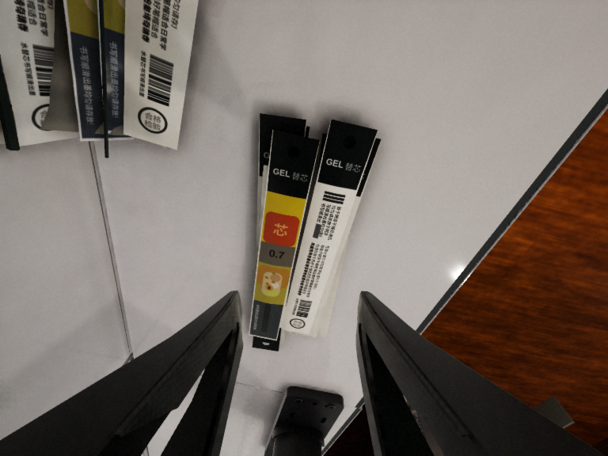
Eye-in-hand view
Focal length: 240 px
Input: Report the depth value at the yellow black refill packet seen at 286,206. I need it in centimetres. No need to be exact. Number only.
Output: 15
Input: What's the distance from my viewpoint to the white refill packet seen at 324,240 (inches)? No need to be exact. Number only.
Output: 6
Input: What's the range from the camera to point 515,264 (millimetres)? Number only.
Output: 1449
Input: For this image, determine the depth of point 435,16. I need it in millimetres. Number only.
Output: 110
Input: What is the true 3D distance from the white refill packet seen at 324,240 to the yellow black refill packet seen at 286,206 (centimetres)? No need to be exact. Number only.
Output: 4
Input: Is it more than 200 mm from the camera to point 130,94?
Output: no
